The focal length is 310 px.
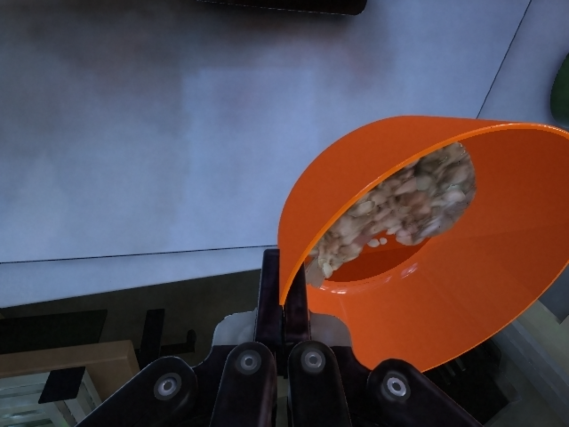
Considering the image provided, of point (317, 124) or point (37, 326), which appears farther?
point (37, 326)

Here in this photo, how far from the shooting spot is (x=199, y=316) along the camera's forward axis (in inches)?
64.62

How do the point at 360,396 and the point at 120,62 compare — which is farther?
the point at 120,62

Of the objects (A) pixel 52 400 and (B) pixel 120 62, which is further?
(A) pixel 52 400

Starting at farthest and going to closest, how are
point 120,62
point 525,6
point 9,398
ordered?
point 9,398 → point 525,6 → point 120,62

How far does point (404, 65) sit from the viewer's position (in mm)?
160

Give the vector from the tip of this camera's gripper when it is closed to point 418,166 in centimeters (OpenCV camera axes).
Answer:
(5.6, -3.9, 0.8)

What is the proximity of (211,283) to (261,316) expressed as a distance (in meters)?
1.506

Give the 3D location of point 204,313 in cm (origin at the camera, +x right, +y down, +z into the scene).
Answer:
(-42.1, 52.9, 163.8)

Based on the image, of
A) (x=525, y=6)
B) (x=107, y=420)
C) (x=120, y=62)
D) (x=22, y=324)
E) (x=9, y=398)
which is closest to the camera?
(x=107, y=420)

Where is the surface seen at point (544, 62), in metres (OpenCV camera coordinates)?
(0.154, -0.089, 0.183)

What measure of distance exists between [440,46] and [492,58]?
3.4 centimetres

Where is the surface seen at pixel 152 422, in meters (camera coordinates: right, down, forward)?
(-0.027, 0.043, 0.064)

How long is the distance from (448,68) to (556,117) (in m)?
0.098

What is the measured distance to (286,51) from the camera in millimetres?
145

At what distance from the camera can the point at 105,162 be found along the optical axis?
157 mm

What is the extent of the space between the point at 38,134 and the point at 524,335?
99.4cm

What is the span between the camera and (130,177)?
0.164 meters

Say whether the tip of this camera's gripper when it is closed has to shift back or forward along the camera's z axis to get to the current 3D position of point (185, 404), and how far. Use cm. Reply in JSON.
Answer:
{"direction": "back", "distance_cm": 5.1}

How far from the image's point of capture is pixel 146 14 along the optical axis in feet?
0.414

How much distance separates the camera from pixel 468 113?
0.185 m

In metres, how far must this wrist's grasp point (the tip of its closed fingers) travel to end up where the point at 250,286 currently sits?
1.526

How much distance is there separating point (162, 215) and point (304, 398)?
143 millimetres

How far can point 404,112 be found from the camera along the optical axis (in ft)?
0.576

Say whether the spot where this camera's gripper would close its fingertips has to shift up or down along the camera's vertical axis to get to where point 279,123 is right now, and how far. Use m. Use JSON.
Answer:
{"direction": "up", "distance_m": 0.068}

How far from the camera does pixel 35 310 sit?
1.383 meters

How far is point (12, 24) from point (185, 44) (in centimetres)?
6.4
